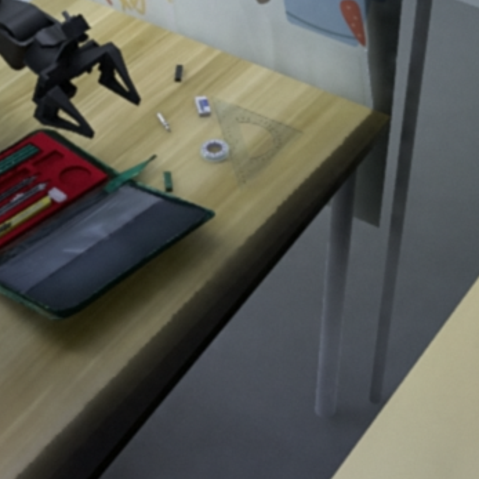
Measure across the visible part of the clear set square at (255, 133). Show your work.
Physical size ~ 10.3 cm
Opposite edges: (226, 142), (285, 124)
Size in pixels = sqrt((285 - 226)**2 + (142 - 124)**2) = 62 px
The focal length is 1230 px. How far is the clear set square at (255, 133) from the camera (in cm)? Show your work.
Depth = focal length * physical size / size in pixels = 1230 * 10.3 / 62 = 204.3 cm
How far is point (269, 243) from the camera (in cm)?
175.9
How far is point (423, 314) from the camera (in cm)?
268.2
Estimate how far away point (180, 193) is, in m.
1.829
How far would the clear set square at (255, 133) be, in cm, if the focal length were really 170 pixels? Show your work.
Depth = focal length * physical size / size in pixels = 170 * 10.3 / 62 = 28.2 cm
